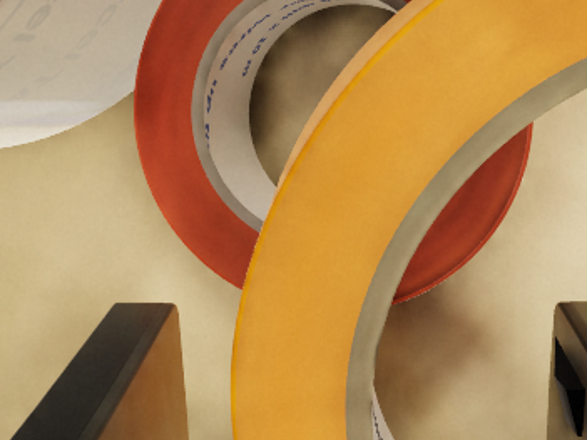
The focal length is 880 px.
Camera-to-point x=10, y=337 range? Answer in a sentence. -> I'd say 15.3 centimetres.
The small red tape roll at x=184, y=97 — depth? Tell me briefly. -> Maybe 11.8 centimetres.
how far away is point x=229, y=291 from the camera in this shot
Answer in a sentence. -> The camera is 14.2 centimetres from point x=229, y=291.
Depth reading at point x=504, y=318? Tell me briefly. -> Maybe 13.1 centimetres.
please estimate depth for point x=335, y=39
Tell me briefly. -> Roughly 13.2 centimetres from the viewpoint.
